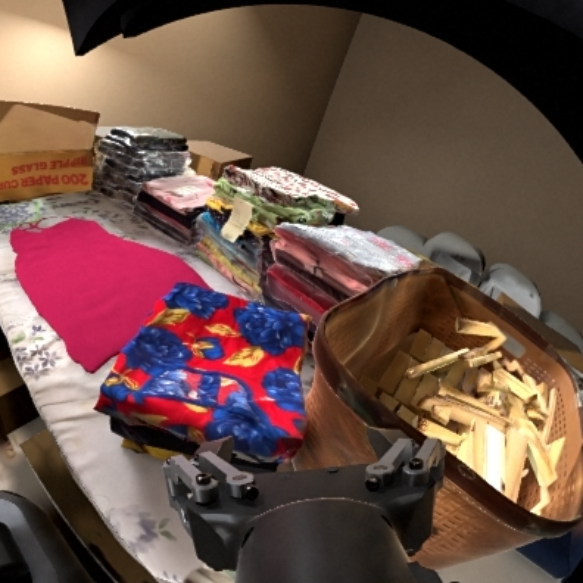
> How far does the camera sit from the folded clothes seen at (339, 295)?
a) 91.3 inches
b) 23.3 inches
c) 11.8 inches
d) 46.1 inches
b
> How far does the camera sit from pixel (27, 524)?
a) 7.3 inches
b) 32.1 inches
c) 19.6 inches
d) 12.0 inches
c
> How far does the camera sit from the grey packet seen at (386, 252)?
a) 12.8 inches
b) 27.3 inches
b
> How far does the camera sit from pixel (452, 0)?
0.4 inches
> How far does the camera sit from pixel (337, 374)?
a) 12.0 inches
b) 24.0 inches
a
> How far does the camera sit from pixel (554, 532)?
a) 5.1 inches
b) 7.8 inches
b
